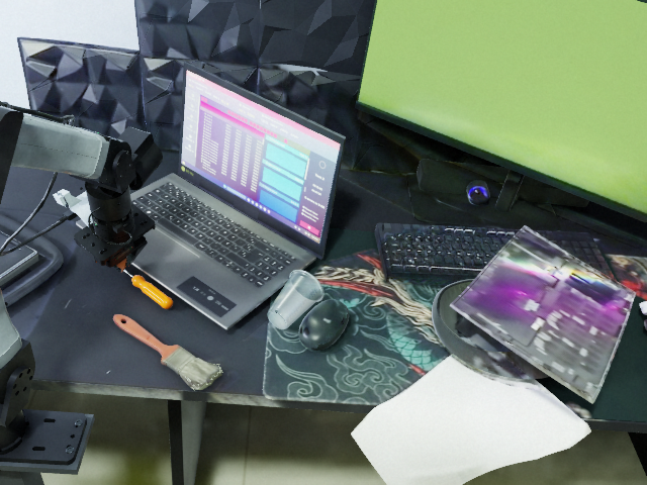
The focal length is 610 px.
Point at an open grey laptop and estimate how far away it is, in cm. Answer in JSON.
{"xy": [259, 147], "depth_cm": 108.8}
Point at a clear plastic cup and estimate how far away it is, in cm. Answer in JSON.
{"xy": [301, 297], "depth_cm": 97.4}
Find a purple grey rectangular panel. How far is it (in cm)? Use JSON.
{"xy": [567, 340], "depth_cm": 93.8}
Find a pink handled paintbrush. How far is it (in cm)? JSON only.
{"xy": [177, 355], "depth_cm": 90.9}
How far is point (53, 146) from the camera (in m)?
0.662
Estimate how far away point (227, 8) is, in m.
1.200
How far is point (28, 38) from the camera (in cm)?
123.8
